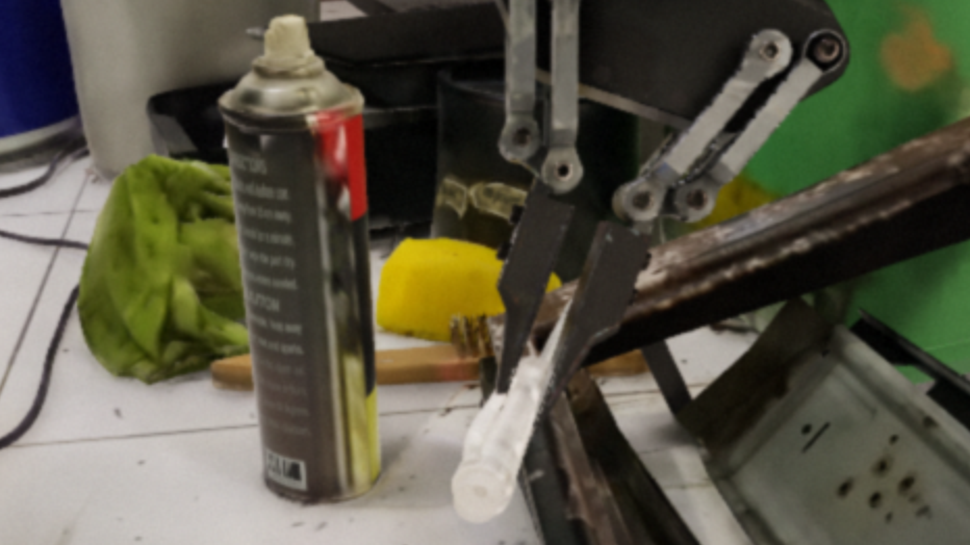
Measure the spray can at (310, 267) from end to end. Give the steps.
True span ≈ 23.8 cm
Opposite edges: (281, 16), (338, 503)
Span in the image = √((338 - 281)² + (503 - 16)²) = 490 px
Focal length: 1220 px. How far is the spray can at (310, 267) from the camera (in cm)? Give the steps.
Distance from the camera = focal length × true span / span in the image = 1220 × 23.8 / 490 = 59.3 cm
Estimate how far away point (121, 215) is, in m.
0.773
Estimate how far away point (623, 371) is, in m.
0.735
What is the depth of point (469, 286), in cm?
77.5
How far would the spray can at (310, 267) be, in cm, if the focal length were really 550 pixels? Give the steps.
Distance from the camera = focal length × true span / span in the image = 550 × 23.8 / 490 = 26.7 cm
